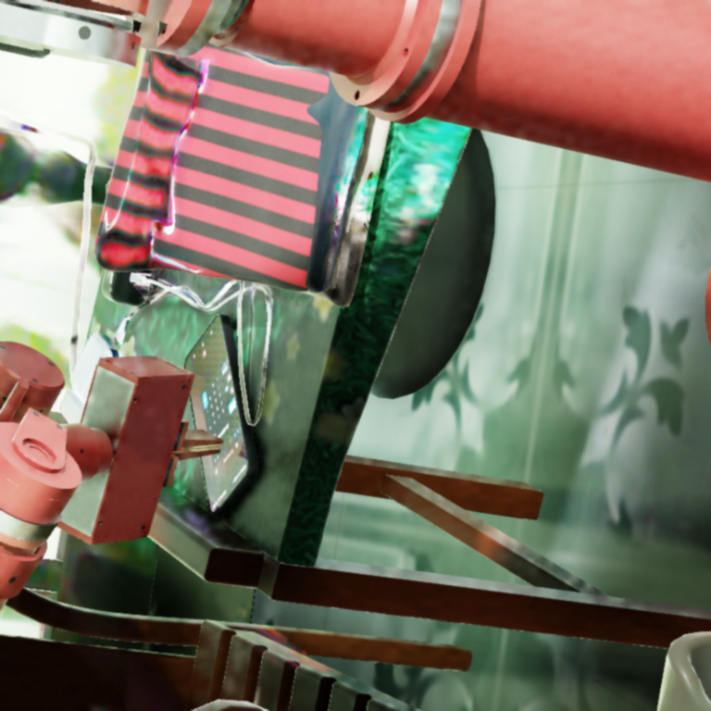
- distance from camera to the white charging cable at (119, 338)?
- About 8.3 ft.
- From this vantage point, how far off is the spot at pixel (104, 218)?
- About 7.7 ft.
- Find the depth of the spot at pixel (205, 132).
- About 7.5 ft.
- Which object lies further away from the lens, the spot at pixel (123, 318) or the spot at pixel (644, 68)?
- The spot at pixel (123, 318).
